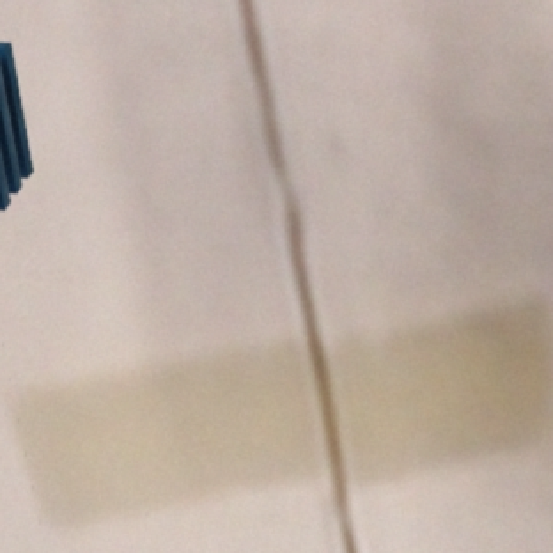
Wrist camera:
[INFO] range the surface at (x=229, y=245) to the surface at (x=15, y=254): 7 centimeters
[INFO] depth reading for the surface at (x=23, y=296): 23 centimeters
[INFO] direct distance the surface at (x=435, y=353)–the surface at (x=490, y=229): 4 centimeters
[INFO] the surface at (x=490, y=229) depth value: 22 centimeters
